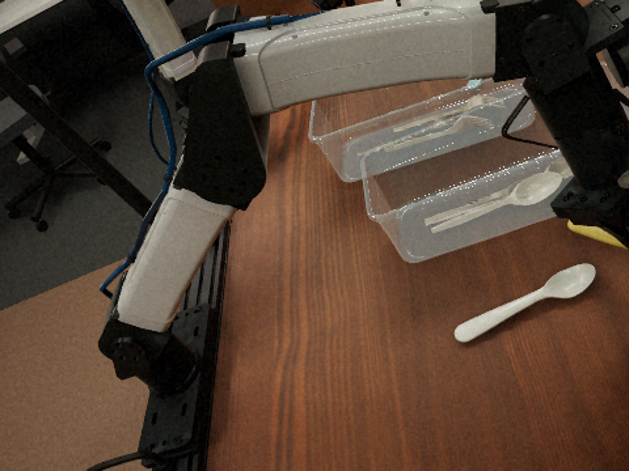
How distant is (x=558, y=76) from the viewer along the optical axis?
0.399 metres

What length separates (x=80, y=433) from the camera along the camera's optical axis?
1.874 metres

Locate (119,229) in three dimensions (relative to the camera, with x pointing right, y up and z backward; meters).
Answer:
(-0.863, 0.026, -2.639)

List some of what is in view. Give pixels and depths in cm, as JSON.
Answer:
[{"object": "white spoon", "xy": [561, 287], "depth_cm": 58.9}]

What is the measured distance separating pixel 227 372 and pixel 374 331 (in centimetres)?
19.6

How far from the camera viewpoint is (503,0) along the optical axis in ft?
1.235

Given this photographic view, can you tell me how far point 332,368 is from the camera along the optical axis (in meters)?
0.658

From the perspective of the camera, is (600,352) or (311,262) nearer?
(600,352)

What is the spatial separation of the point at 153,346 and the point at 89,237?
226.9 cm

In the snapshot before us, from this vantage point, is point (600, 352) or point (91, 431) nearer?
point (600, 352)

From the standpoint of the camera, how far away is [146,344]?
24.09 inches

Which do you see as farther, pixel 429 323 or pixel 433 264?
pixel 433 264

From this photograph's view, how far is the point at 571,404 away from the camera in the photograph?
50.9cm

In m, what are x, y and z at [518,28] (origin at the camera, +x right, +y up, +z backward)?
(0.137, 0.140, -0.381)

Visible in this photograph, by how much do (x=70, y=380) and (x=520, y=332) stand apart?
1882 millimetres

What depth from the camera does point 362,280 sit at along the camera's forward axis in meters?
0.728

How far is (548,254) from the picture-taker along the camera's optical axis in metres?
0.627

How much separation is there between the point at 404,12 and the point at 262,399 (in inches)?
18.06
